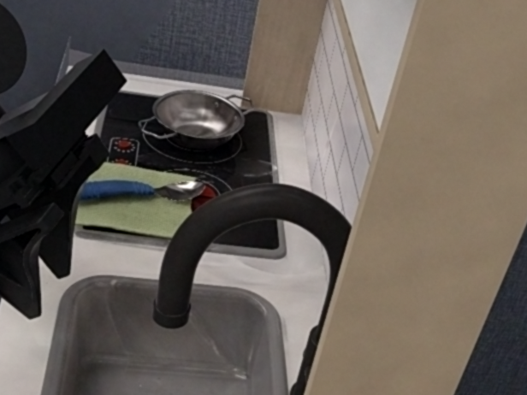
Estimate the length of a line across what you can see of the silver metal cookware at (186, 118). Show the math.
Actual size ~ 9.6 cm
Edge pixels: (153, 114), (243, 125)
Size in the image = sqrt((243 - 153)**2 + (125 - 114)**2) = 91 px
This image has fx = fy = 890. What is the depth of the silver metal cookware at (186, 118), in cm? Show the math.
Distance from the camera = focal length * actual size / size in the image = 890 * 9.6 / 91 = 93.9 cm
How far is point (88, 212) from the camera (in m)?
0.820
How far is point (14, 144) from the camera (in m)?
0.511
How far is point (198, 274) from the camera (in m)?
0.793
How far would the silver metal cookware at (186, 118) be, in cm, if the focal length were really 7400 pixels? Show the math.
Distance from the camera = focal length * actual size / size in the image = 7400 * 9.6 / 91 = 780.7 cm
